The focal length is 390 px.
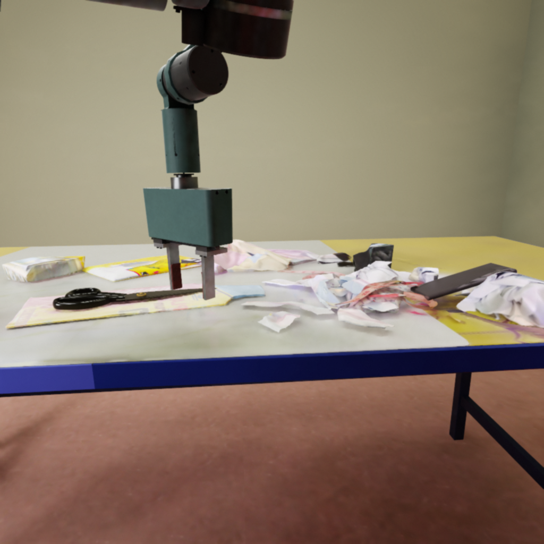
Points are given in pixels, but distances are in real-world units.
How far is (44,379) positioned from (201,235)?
261mm

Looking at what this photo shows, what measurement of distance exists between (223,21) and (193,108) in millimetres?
241

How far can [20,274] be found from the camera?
2.818 feet

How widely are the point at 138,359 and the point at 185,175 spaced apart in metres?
0.25

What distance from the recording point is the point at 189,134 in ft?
1.71

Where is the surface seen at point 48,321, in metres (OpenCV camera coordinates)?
(-0.349, 0.077, 0.617)

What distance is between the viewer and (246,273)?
3.049 ft

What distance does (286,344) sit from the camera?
537 mm

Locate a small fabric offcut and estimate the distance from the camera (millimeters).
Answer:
(285, 321), 601 millimeters

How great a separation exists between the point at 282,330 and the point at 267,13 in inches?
15.89

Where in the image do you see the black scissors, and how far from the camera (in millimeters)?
(99, 298), 700 millimeters

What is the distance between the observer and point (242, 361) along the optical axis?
1.639ft

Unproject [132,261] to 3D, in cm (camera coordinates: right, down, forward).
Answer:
(-35.9, -2.7, 101.3)

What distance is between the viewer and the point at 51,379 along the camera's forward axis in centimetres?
48.6

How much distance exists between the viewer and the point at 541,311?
1.820 feet

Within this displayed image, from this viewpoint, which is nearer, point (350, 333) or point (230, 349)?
point (230, 349)

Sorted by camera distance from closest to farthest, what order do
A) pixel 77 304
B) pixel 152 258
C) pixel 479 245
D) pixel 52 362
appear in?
1. pixel 52 362
2. pixel 77 304
3. pixel 152 258
4. pixel 479 245

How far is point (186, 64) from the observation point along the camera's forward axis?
17.27 inches

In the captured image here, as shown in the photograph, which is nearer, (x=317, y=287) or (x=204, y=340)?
(x=204, y=340)
